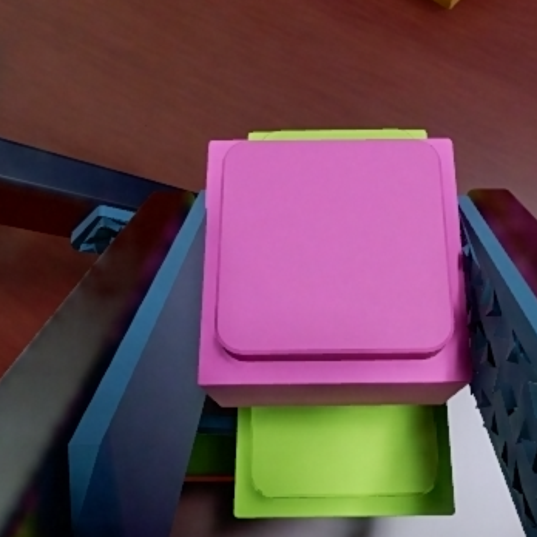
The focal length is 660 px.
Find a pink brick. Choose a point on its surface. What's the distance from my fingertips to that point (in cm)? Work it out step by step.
Where the fingertips would meet: pixel (330, 256), depth ≈ 9.3 cm
Pink brick: pixel (371, 261), depth ≈ 7.5 cm
Forward = object depth - fingertip depth = 7.5 - 9.3 = -1.8 cm
Right of the fingertips ≈ 0.4 cm
Down from the fingertips ≈ 0.0 cm
Distance = sqrt(forward^2 + right^2 + down^2) = sqrt((-1.8)^2 + 0.4^2 + 0.0^2) = 1.8 cm
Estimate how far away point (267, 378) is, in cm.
7.5
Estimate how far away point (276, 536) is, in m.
0.14
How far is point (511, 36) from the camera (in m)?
0.18
